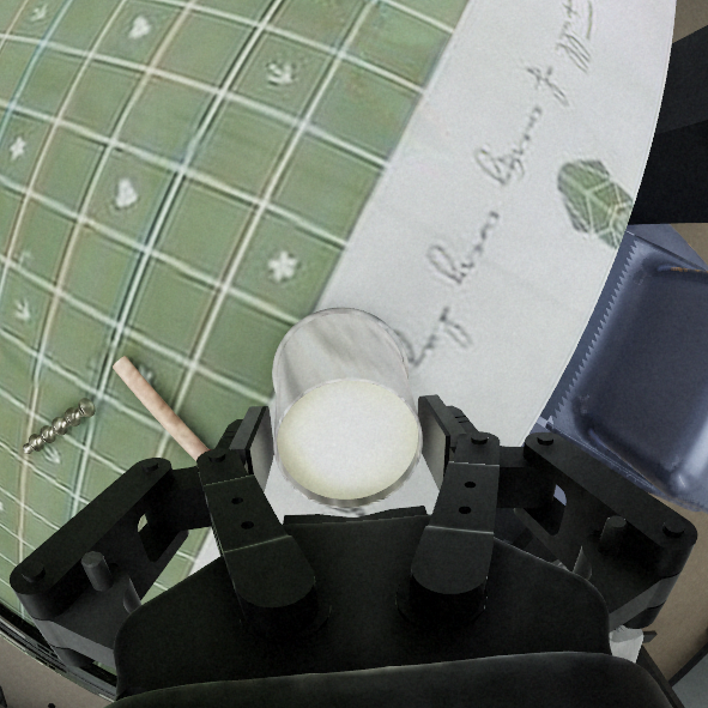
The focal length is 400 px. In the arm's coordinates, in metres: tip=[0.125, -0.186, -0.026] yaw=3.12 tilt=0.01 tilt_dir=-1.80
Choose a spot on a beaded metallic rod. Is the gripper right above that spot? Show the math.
Beaded metallic rod: at (60, 423)
Going straight down, the gripper lands at: (339, 372)
Gap right in the picture ≈ -0.179 m
Gap up in the picture ≈ -0.026 m
Picture right, in the arm's axes = (cos(yaw), sin(yaw)) = (cos(3.12), sin(3.12)) = (-1.000, 0.022)
Picture up, in the arm's axes = (-sin(yaw), cos(yaw)) = (-0.022, -1.000)
Move = gap right × picture right + gap up × picture up = -0.179 × (-1.000, 0.022) + (-0.026) × (-0.022, -1.000) = (0.180, 0.022) m
Target = tip + move = (0.125, -0.186) + (0.180, 0.022) = (0.305, -0.164) m
Length of the move = √(0.180² + 0.022²) = 0.181 m
Lined up (within 0.02 m)? 0.181 ≥ 0.02, so no
